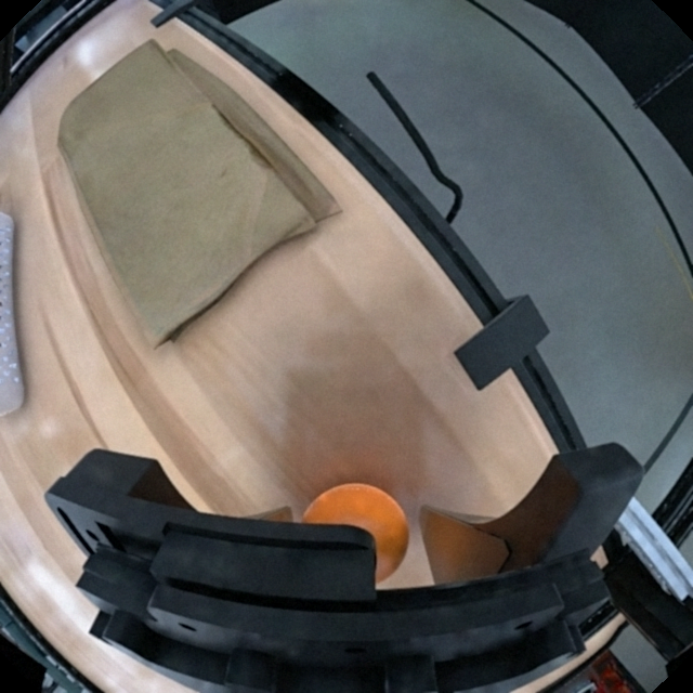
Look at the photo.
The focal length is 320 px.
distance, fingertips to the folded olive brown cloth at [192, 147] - 8.8 in
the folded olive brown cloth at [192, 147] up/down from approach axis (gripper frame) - 7.4 in up
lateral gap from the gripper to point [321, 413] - 0.7 in left
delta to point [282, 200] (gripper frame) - 1.5 in left / 5.8 in up / 2.0 in forward
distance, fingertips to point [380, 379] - 2.8 in
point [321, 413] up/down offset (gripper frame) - 1.7 in up
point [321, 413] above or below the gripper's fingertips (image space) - above
